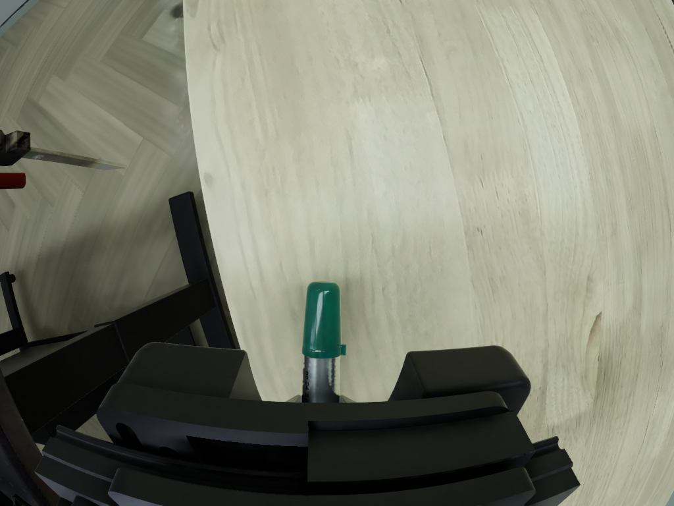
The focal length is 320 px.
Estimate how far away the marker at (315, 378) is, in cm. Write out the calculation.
Real size ~ 1.7 cm
Endpoints: (302, 378), (340, 378)
Size in the image = 340 - 302 = 38 px
Distance from the camera = focal length * real size / size in the image = 320 * 1.7 / 38 = 14.3 cm
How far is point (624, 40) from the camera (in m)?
0.146
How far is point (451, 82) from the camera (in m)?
0.158
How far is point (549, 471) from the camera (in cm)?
3.1
